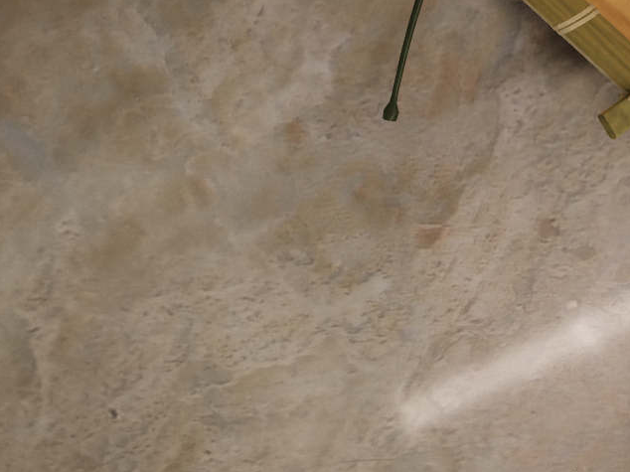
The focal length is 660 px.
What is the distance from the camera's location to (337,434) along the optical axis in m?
0.22

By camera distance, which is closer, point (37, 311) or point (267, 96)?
point (267, 96)

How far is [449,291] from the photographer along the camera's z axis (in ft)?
0.66

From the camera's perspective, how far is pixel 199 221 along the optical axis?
0.649 feet

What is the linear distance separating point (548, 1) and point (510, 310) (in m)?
0.09

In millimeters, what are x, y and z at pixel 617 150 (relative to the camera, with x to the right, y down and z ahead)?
(85, -24, 185)

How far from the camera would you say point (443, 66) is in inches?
7.13

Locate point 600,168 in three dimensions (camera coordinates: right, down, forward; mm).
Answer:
(81, -19, 187)

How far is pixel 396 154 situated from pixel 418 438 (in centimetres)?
9.4

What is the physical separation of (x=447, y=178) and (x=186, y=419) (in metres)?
0.12

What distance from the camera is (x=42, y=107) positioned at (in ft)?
0.62

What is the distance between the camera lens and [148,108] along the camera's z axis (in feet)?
0.62

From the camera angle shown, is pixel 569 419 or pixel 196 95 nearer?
pixel 196 95

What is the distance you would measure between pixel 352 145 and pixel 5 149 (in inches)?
4.00

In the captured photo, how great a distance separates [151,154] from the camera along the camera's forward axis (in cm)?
19.3

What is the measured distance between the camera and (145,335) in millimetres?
210

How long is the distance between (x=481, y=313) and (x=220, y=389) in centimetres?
8.6

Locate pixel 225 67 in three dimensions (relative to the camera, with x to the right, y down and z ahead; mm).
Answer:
(-25, -47, 184)

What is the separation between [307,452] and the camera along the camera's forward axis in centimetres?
22.0

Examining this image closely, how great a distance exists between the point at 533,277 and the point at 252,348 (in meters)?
0.09

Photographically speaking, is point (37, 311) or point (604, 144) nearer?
point (604, 144)
